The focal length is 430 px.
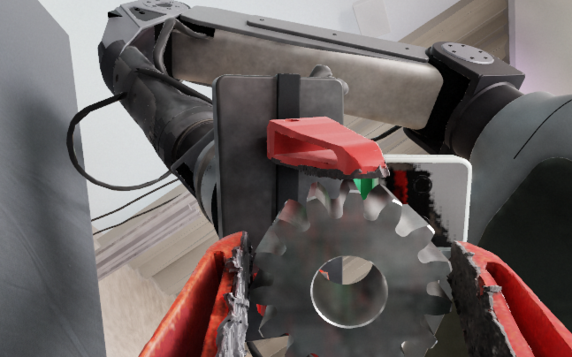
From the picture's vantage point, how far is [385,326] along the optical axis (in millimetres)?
88

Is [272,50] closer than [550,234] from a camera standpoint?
No

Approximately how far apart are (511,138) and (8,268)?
43.9 centimetres

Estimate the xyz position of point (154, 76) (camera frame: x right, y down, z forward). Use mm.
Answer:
(-111, -86, 372)

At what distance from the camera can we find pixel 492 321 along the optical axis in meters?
0.07

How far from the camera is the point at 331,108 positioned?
175 mm

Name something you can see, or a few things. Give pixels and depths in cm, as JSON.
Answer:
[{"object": "silver gear", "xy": [396, 244], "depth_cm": 8.6}]

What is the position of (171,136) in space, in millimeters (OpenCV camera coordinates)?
(-86, -31, 330)

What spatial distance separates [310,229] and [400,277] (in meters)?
0.02

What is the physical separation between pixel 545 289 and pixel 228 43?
0.40 metres

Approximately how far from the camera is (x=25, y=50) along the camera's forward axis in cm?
68.0

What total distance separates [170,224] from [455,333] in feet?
3.11

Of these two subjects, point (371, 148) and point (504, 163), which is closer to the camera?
point (371, 148)

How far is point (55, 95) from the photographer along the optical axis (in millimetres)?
677

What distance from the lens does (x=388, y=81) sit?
488 mm

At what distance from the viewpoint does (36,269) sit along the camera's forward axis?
1.207ft

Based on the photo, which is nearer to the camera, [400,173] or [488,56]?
[400,173]

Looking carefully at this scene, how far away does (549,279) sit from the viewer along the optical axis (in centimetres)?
34.3
